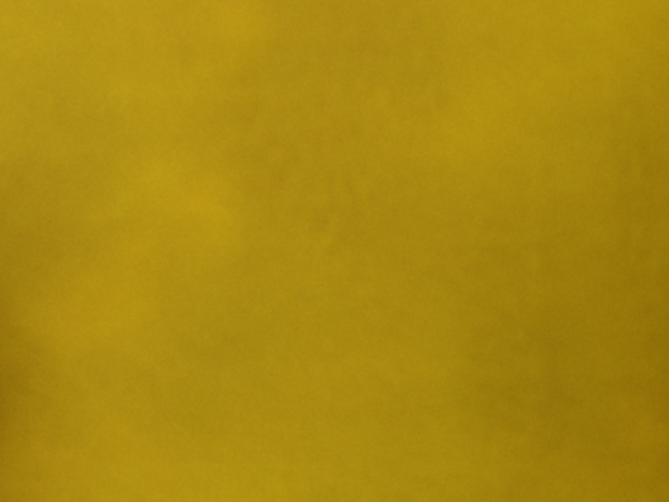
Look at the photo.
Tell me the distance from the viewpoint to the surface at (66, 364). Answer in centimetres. 8.0 cm
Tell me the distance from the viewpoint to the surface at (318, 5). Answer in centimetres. 7.5 cm
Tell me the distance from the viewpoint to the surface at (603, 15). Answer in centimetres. 7.6 cm
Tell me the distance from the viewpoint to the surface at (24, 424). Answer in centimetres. 8.0 cm
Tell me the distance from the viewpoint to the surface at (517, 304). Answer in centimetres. 8.0 cm
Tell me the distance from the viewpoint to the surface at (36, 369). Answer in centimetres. 8.0 cm
